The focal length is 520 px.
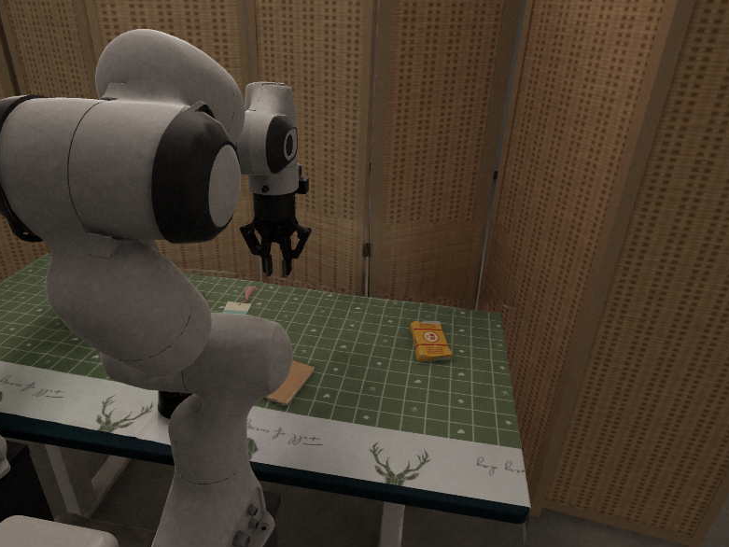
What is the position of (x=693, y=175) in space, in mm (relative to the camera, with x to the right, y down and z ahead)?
(721, -213, 1193)

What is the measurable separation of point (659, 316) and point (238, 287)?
113.7 cm

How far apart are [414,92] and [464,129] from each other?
0.697 feet

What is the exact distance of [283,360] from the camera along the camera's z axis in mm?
664

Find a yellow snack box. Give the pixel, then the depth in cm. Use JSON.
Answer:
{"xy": [422, 336], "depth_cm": 132.7}

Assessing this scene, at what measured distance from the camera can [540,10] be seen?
4.703 ft

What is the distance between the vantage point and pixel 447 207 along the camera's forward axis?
5.435 feet

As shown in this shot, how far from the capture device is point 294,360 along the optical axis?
1.250 meters

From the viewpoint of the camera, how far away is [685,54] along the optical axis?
1101 millimetres

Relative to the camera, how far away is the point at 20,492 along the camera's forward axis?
96.6 centimetres

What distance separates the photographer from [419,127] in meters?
1.482

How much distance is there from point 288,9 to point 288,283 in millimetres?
847

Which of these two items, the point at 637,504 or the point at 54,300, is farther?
the point at 637,504

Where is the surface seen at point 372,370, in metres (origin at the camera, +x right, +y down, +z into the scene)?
(0.019, 0.228, 1.232)

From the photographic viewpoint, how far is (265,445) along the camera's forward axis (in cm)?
100.6

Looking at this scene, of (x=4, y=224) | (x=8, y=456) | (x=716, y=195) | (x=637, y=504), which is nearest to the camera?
(x=8, y=456)

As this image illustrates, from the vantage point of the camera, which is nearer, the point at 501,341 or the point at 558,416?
the point at 501,341

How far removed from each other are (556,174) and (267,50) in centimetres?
87.9
